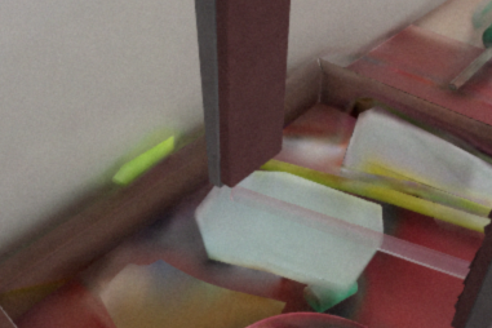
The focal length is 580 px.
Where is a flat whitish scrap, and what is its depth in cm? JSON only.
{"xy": [252, 240], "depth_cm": 23.7}
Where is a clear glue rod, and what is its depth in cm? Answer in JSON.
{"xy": [382, 243], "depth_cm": 22.6}
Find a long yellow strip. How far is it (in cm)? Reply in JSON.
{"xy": [379, 191], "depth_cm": 25.6}
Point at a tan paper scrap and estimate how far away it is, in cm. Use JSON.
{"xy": [147, 309], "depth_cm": 22.5}
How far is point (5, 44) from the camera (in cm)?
19.5
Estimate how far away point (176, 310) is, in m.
0.223
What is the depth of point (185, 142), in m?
0.283
